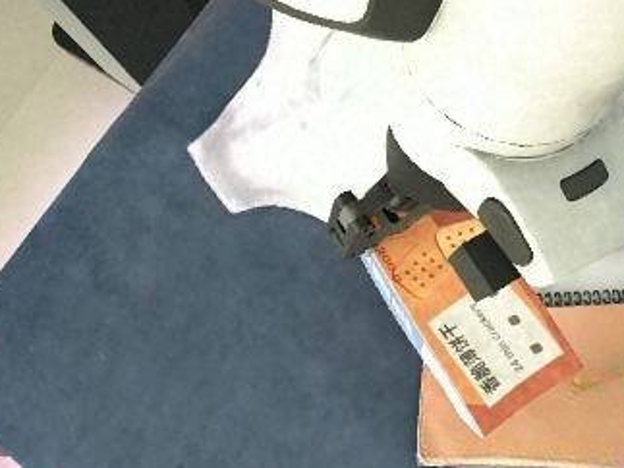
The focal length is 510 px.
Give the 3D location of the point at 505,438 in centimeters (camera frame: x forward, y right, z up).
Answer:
(41.7, 16.3, -17.1)

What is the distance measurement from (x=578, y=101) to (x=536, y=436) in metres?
0.34

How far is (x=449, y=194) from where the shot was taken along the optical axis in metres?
0.25

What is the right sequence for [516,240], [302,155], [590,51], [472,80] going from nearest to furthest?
[590,51], [472,80], [516,240], [302,155]

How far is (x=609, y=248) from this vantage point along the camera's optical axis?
197 millimetres

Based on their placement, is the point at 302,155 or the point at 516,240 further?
the point at 302,155

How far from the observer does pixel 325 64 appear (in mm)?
509

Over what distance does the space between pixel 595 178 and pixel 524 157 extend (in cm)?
3.2

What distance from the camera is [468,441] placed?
42.0 cm

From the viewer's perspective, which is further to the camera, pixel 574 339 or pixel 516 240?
pixel 574 339

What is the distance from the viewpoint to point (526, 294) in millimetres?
355

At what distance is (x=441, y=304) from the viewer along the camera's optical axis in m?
0.36

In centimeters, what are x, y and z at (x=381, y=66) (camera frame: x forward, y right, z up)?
(50.2, 6.9, 16.4)

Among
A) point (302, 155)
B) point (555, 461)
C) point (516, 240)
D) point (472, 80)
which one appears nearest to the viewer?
point (472, 80)

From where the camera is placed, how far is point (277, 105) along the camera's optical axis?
507 mm

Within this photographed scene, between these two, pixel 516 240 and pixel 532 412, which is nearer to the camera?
pixel 516 240

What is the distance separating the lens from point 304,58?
1.683 ft

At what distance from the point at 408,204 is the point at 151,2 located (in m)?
0.61

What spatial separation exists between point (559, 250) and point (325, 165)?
31.6 centimetres

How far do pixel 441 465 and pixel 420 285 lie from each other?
0.17 meters

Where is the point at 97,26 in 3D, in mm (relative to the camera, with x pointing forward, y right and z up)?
(688, -277, 270)

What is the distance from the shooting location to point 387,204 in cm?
29.5

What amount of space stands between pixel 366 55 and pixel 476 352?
310 mm
